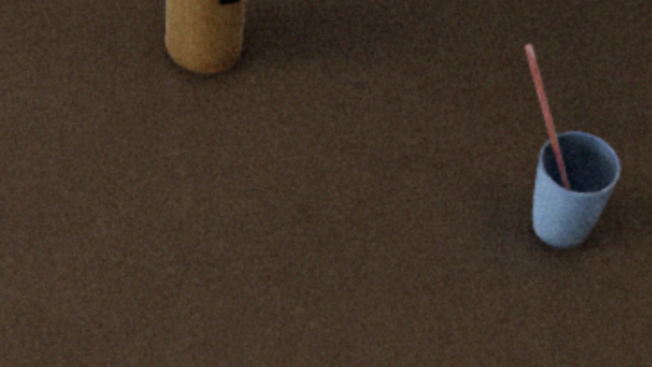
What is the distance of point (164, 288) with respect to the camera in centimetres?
155.1

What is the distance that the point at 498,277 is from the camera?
5.240ft

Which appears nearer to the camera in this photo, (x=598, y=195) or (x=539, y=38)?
(x=598, y=195)

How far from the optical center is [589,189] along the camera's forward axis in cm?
162.2

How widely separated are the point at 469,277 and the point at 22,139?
1.532 feet

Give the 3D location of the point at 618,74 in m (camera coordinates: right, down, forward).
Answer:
(0.321, -0.120, 1.778)

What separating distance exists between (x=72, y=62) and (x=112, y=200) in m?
0.185

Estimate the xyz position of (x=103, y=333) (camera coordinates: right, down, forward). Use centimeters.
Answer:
(-20.5, 13.9, 151.5)

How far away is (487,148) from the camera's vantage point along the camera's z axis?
1696 mm

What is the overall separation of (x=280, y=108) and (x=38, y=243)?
0.968 ft

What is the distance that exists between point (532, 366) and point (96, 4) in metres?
0.616

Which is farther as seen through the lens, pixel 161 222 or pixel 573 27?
pixel 573 27

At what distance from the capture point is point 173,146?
165.6cm

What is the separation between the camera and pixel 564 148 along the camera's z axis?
1.595 meters

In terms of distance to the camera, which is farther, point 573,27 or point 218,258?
point 573,27

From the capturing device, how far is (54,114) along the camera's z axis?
1.665 m

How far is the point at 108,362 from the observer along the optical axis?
1497 mm
